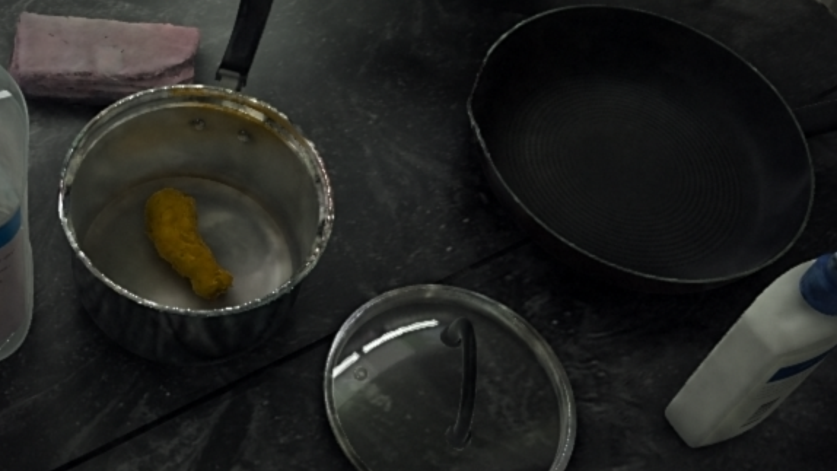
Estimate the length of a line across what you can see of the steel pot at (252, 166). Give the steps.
Physical span ≈ 16.5 cm
Edge pixels: (60, 176), (304, 132)
Span in pixels = √((304 − 60)² + (176 − 132)²) = 248 px
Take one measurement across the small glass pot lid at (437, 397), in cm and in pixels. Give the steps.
Physical span ≈ 16.9 cm
Edge pixels: (331, 344), (566, 462)
Span in pixels = √((566 − 331)² + (462 − 344)²) = 263 px
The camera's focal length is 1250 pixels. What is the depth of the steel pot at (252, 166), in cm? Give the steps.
Distance from the camera = focal length × physical span ÷ span in pixels = 1250 × 16.5 ÷ 248 = 83.2 cm
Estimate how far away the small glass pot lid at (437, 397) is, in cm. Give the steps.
Distance from the camera = focal length × physical span ÷ span in pixels = 1250 × 16.9 ÷ 263 = 80.3 cm
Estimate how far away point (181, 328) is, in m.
0.772
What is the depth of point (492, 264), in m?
0.917
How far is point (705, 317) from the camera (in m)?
0.912
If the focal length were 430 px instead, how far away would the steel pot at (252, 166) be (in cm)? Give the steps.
Distance from the camera = focal length × physical span ÷ span in pixels = 430 × 16.5 ÷ 248 = 28.6 cm
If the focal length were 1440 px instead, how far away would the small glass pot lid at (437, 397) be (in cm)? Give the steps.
Distance from the camera = focal length × physical span ÷ span in pixels = 1440 × 16.9 ÷ 263 = 92.5 cm
